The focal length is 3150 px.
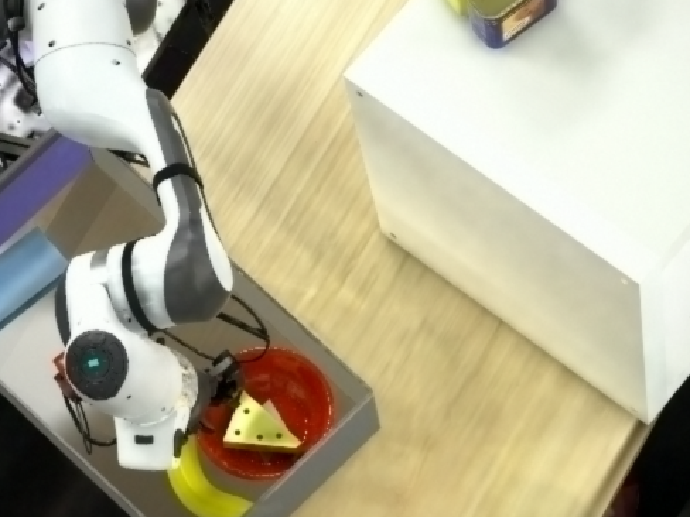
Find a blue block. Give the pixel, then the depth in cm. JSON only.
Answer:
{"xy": [31, 263], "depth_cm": 366.9}

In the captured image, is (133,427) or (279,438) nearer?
(133,427)

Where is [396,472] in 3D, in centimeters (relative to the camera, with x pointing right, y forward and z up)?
(5.8, 354.5, -24.1)

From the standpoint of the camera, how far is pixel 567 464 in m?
3.527

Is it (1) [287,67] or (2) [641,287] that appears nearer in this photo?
(2) [641,287]

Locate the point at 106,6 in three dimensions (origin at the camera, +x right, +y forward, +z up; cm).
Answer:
(-25.2, 333.4, 26.7)

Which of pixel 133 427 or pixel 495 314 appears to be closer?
pixel 133 427

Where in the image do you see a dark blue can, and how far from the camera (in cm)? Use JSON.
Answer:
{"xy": [504, 2], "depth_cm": 320.9}

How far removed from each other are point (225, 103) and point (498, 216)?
558mm

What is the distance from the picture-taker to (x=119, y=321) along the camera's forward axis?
3229mm

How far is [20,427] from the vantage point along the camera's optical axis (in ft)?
15.516

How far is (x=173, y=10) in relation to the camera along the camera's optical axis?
406.9 centimetres

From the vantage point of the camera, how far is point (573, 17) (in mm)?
3281

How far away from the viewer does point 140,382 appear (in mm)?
3191

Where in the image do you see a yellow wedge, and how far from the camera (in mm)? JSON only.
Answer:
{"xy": [255, 432], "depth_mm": 3548}

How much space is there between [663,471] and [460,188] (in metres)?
1.380

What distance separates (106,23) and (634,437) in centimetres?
75.9

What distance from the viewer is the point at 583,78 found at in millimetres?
3253

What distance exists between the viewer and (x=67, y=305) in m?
3.240

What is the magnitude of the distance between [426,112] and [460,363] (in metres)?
0.430
